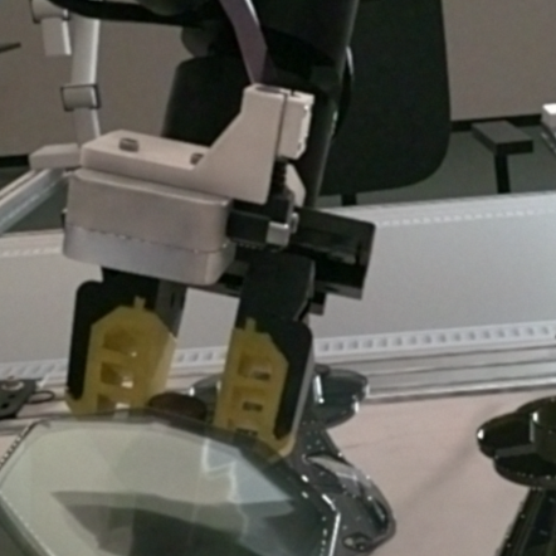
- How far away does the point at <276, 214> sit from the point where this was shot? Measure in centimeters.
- 33.3 cm
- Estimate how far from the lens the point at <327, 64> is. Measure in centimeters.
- 42.1 cm
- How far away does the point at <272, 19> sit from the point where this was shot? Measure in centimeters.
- 40.7 cm
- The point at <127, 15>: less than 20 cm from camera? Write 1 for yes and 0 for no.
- 0
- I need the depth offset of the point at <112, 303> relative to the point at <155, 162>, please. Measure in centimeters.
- 5.6 cm
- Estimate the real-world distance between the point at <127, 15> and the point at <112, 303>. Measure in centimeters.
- 9.4 cm
